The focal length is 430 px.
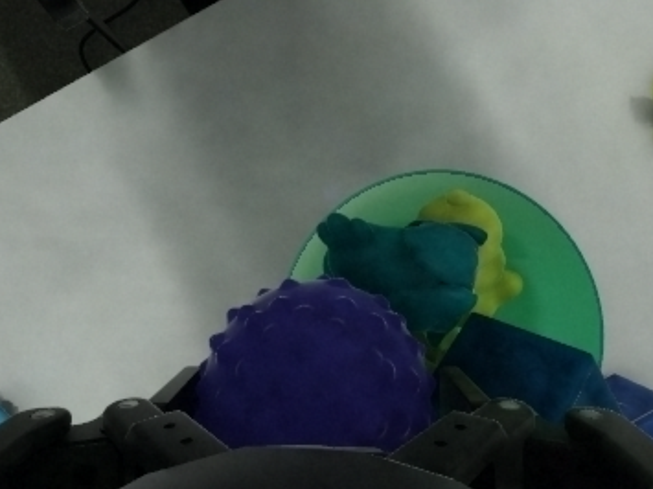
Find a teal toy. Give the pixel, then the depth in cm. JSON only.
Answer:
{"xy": [436, 265], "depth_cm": 17.0}

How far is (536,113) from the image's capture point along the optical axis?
0.284m

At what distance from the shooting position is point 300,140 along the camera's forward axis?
0.287 meters

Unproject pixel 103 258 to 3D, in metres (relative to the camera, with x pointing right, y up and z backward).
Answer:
(-0.149, -0.007, -0.289)

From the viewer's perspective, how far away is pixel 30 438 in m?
0.099

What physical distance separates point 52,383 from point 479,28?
373 mm

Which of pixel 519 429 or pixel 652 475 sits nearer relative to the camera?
pixel 652 475

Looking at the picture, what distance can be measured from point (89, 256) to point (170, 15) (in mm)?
843

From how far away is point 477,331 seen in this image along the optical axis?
19.7cm

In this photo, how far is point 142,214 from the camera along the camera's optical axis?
0.289 m

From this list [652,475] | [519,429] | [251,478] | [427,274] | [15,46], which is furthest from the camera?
[15,46]

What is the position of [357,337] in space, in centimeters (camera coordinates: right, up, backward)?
(0.9, -2.8, -13.5)

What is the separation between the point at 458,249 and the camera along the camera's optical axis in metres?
0.174

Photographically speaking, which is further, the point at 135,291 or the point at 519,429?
the point at 135,291

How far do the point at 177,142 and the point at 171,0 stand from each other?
83.3 cm

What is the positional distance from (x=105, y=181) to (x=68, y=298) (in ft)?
0.268

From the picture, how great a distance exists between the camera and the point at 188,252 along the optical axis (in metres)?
0.288

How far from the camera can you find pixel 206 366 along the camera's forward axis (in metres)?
0.152
